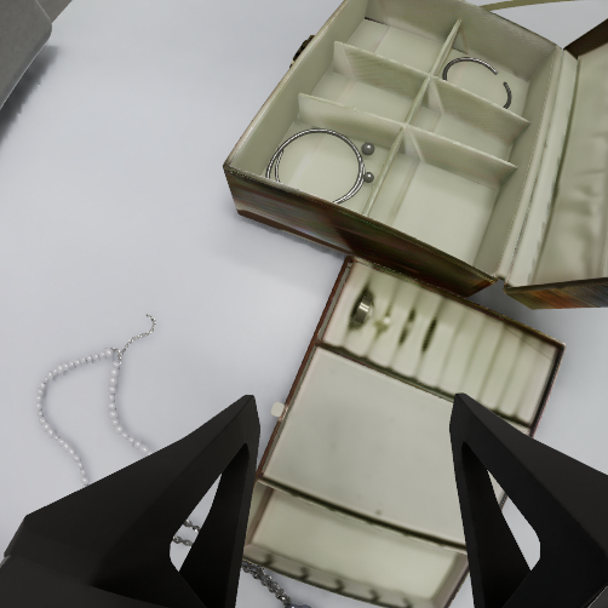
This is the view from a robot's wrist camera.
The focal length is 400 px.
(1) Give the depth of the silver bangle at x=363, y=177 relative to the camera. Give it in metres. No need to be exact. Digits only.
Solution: 0.27
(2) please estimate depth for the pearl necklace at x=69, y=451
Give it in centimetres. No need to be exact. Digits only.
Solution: 26
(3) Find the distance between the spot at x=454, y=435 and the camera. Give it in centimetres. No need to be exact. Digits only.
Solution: 10
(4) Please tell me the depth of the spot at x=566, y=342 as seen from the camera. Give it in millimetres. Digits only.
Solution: 257
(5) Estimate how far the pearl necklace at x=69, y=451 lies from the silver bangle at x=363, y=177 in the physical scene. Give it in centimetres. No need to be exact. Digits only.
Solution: 30
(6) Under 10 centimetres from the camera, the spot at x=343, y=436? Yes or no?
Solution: No.
